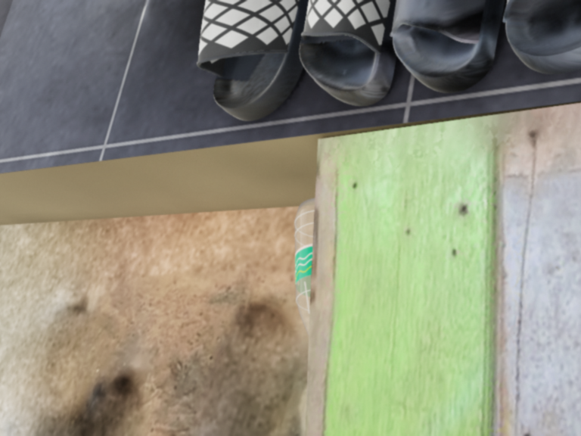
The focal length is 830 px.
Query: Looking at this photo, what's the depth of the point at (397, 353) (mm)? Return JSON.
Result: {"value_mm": 717}
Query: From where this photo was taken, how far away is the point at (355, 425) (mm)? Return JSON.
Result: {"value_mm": 735}
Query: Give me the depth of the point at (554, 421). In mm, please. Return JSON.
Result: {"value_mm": 623}
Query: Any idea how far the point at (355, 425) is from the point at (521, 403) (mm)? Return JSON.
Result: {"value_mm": 159}
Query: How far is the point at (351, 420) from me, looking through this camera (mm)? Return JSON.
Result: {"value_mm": 738}
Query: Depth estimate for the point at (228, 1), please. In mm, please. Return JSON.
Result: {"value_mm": 827}
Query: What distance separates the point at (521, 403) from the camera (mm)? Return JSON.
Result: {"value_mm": 641}
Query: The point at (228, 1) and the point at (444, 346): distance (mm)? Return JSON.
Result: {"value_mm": 396}
